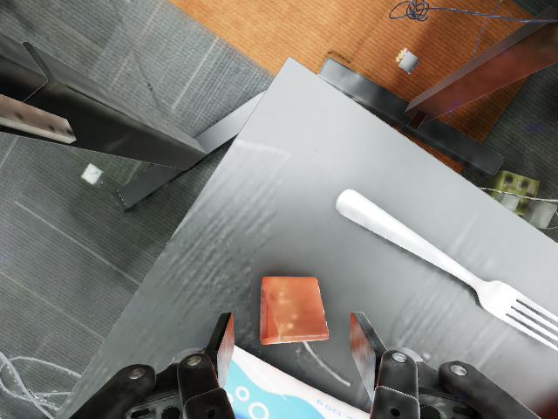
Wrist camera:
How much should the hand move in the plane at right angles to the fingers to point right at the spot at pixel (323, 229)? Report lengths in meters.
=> 0.023 m to the right, 0.046 m up
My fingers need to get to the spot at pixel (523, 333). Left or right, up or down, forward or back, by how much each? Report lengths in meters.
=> 0.166 m to the right, 0.028 m down, 0.035 m forward
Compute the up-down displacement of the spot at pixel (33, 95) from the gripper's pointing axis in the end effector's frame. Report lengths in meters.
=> 0.171 m up
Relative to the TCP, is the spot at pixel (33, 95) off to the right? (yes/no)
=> No
